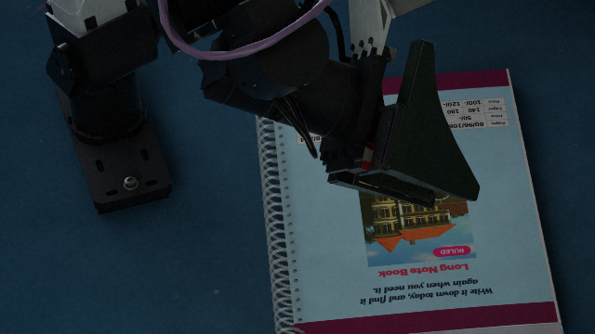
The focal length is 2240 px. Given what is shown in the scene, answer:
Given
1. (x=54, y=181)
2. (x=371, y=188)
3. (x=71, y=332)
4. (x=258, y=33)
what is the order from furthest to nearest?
1. (x=54, y=181)
2. (x=71, y=332)
3. (x=371, y=188)
4. (x=258, y=33)

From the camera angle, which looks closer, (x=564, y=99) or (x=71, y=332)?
(x=71, y=332)

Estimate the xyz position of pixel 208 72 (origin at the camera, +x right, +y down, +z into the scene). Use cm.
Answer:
(-6.5, -6.9, 163.8)

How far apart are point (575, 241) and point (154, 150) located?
1.218 ft

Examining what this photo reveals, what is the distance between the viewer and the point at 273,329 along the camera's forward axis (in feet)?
5.99

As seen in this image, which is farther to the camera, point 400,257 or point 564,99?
point 564,99

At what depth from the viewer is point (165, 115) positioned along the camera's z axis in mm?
2007

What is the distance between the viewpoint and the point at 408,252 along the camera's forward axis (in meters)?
1.85

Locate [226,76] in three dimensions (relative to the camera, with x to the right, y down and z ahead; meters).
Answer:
(-0.051, -0.065, 1.597)

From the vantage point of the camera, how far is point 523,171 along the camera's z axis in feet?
6.26

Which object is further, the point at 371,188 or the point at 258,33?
the point at 371,188

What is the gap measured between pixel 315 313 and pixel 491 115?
0.880 ft

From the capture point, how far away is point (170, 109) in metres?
2.01

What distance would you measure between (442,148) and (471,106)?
340 mm

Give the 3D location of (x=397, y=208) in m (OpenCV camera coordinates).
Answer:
(0.084, 0.035, 1.884)

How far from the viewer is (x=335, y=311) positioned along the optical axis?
1.81m

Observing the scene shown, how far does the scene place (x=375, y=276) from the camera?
1.83 meters

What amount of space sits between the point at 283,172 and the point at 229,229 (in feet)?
0.23

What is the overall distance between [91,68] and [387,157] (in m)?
0.35

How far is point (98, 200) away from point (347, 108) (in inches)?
13.61

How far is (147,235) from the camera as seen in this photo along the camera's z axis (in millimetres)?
1906

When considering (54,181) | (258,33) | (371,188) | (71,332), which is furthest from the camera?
(54,181)

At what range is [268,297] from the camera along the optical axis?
6.069ft
